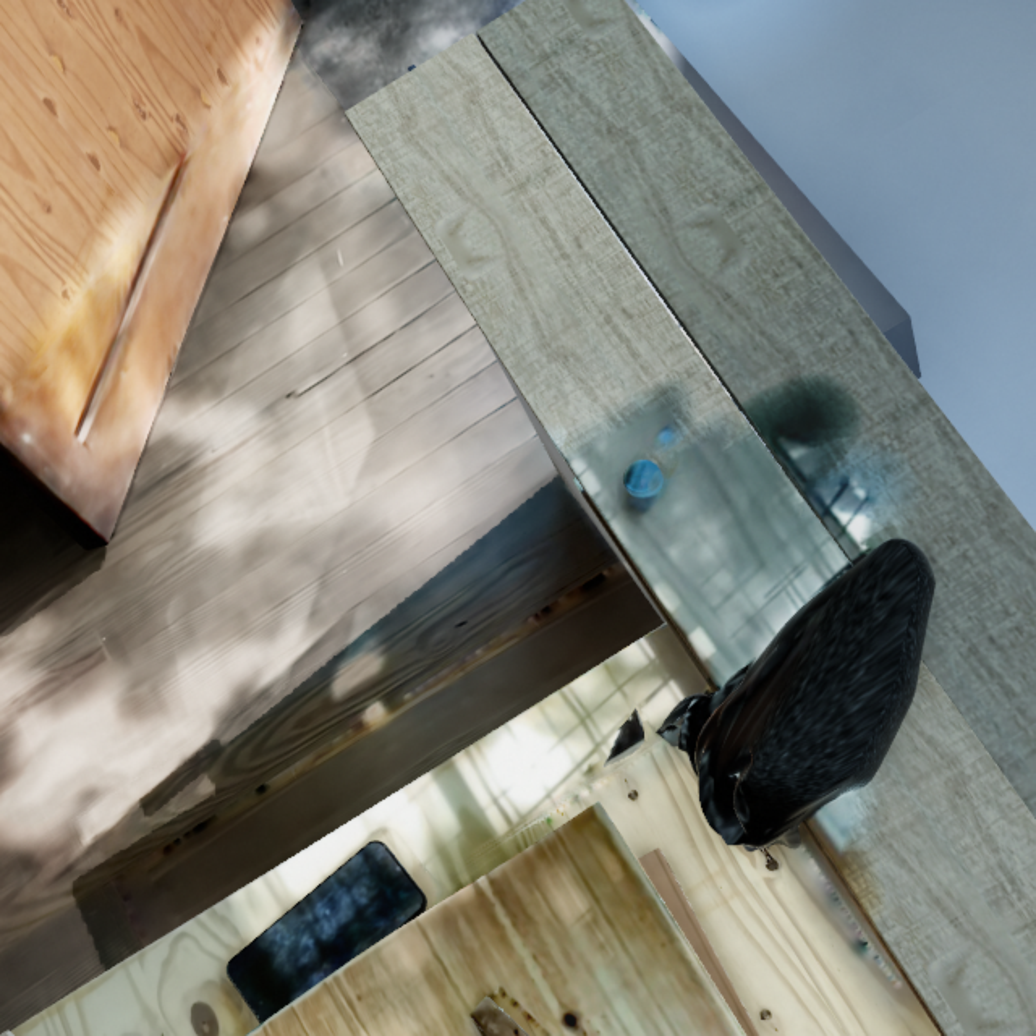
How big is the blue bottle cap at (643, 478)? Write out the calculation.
Physical size ≈ 3.2 cm
Endpoints: (629, 493), (657, 465)
Apparent size = √((657 - 629)² + (493 - 465)²) = 40 px
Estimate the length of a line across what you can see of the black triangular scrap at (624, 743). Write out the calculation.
Physical size ≈ 4.6 cm
Endpoints: (606, 767), (642, 721)
Apparent size = √((642 - 606)² + (767 - 721)²) = 58 px
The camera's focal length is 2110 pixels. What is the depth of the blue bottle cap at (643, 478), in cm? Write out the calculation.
Distance from the camera = focal length · physical size / apparent size = 2110 · 3.2 / 40 = 168.8 cm
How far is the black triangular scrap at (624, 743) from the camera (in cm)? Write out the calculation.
Distance from the camera = focal length · physical size / apparent size = 2110 · 4.6 / 58 = 167.3 cm
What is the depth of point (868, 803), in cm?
157.7
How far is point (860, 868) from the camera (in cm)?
155.8
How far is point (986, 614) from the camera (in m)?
1.614
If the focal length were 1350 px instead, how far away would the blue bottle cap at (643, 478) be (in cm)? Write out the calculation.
Distance from the camera = focal length · physical size / apparent size = 1350 · 3.2 / 40 = 108.0 cm
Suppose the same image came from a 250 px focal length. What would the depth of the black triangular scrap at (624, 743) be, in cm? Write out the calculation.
Distance from the camera = focal length · physical size / apparent size = 250 · 4.6 / 58 = 19.8 cm
